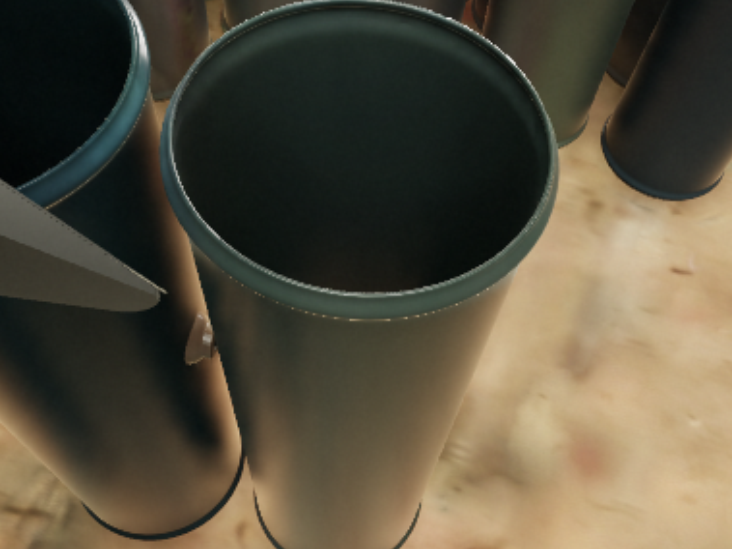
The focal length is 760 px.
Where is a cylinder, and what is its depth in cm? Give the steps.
Position in the image: (402, 122)
Edge pixels: (313, 0), (441, 452)
Apparent size = √((441 − 313)² + (452 − 0)²) = 470 px
Actual size ≈ 14.1 cm
Distance from the camera = focal length × actual size ÷ apparent size = 760 × 14.1 ÷ 470 = 22.8 cm
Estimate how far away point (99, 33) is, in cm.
19.8
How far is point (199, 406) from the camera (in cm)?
29.1
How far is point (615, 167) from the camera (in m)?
0.518
